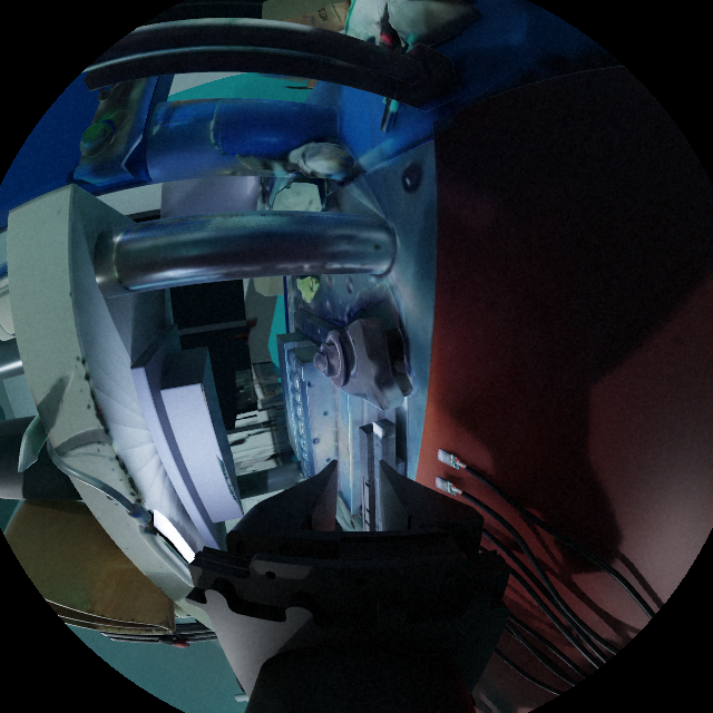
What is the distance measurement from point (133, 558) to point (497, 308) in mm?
292

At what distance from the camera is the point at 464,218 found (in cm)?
11.4

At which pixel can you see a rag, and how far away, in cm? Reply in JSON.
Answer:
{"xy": [337, 168], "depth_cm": 20.3}

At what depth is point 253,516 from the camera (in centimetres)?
6.6

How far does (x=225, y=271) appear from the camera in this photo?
0.138 m

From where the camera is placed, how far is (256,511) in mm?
70

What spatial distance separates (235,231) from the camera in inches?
5.07

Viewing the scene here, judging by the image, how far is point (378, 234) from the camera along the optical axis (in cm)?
16.7

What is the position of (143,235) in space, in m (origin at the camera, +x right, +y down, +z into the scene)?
(-0.116, -0.066, 0.106)

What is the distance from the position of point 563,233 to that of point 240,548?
0.484 ft

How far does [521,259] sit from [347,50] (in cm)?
11.9

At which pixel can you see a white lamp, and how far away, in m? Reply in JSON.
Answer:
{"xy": [165, 536], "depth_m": 0.104}

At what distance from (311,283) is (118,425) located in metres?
0.254

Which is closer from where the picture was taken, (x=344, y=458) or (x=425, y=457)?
(x=425, y=457)

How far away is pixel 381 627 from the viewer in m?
0.038

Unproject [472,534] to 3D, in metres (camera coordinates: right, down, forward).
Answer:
(0.034, 0.052, 0.063)

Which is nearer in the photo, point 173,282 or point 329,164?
point 173,282

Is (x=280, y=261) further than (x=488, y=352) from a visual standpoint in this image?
Yes

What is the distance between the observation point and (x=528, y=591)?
3.12 inches

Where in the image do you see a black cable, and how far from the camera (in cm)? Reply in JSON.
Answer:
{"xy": [529, 589], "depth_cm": 7.9}
